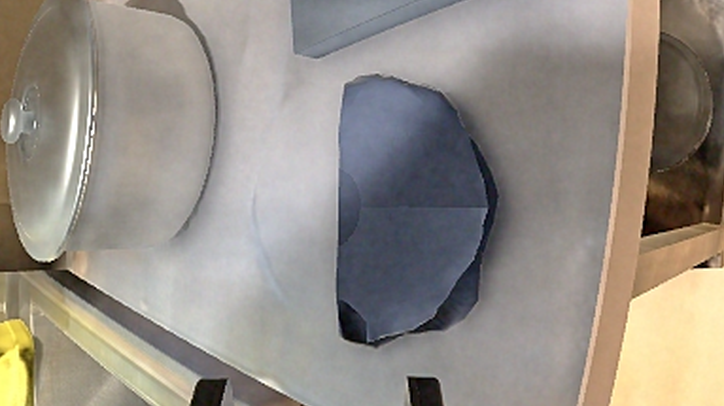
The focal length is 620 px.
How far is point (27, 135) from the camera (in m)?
0.362
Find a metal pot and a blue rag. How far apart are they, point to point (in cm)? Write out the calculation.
Metal pot: at (142, 129), depth ≈ 32.6 cm
Blue rag: at (411, 191), depth ≈ 24.4 cm
Gap in the image plane ≈ 14.5 cm
Depth gap = 32.6 − 24.4 = 8.2 cm
Total distance = √(gap in the image plane² + depth gap²) = √(14.5² + 8.2²) = 16.7 cm
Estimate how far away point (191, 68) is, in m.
0.352
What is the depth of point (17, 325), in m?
0.709
